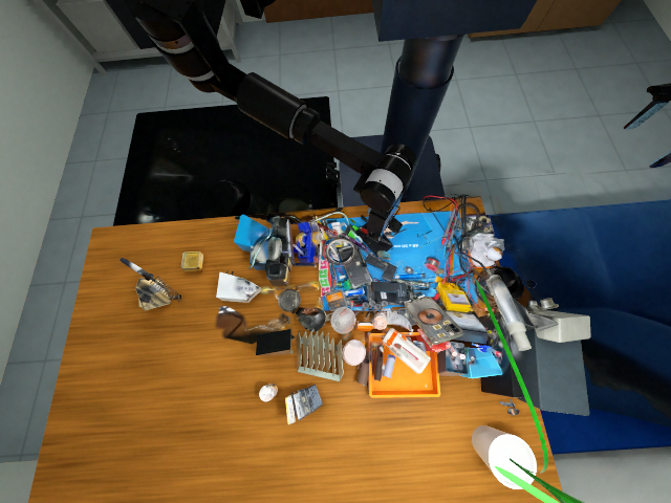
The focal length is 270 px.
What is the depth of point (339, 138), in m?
0.444
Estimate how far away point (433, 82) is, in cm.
69.5
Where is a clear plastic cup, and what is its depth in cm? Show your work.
Position in the image: (340, 324)
Edge pixels: (343, 307), (343, 334)
Apparent size = 334 - 307 = 27 px
Real size ≈ 6.8 cm
Distance = focal length * real size / apparent size = 270 * 6.8 / 27 = 68.0 cm
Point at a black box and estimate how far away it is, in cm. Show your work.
Position in the image: (274, 342)
Edge pixels: (256, 344), (291, 341)
Apparent size = sqrt((291 - 256)^2 + (344 - 341)^2) = 35 px
Real size ≈ 8.9 cm
Distance = focal length * real size / apparent size = 270 * 8.9 / 35 = 68.7 cm
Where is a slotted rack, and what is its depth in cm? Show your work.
Position in the image: (332, 376)
Edge pixels: (296, 356), (341, 356)
Apparent size = 341 - 296 = 45 px
Real size ≈ 12.0 cm
Distance = focal length * real size / apparent size = 270 * 12.0 / 45 = 72.0 cm
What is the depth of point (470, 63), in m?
1.839
